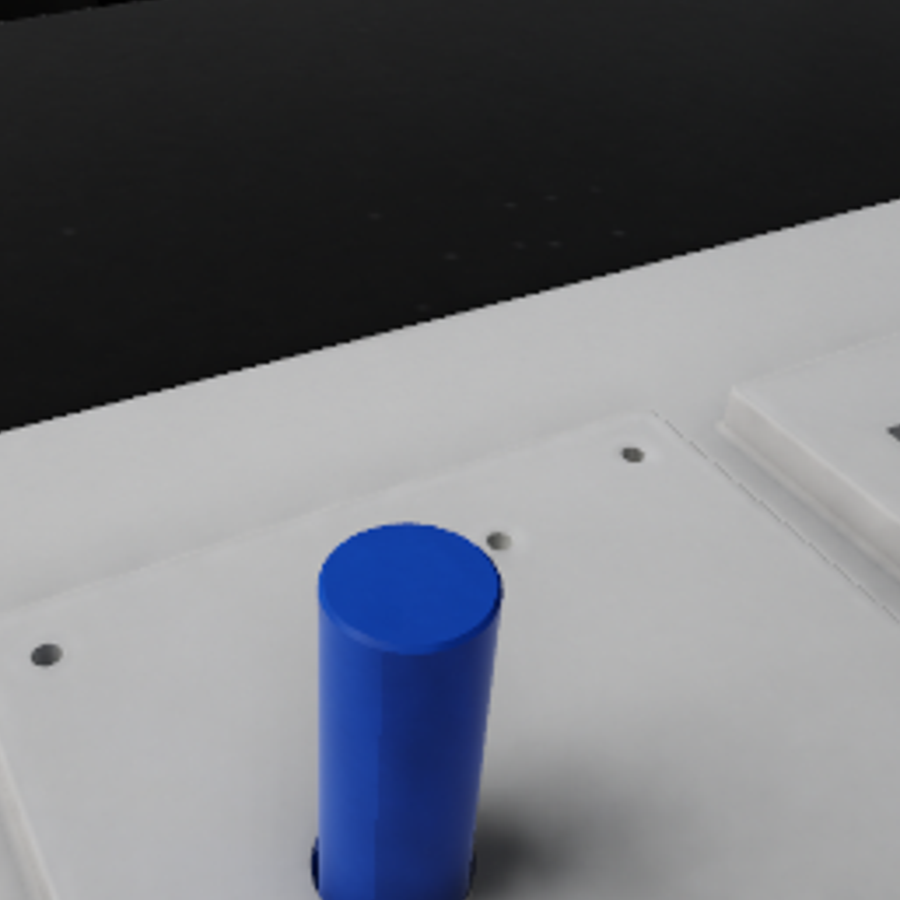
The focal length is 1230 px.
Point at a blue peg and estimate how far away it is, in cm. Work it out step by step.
Position in the image: (379, 852)
Opposite edges: (319, 730), (486, 730)
Span in the image = 486 - 319 = 167 px
Physical span ≈ 1.5 cm
Depth = focal length × physical span / span in the image = 1230 × 1.5 / 167 = 11.0 cm
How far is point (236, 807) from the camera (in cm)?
13.5
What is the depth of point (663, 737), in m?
0.146
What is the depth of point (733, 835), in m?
0.136
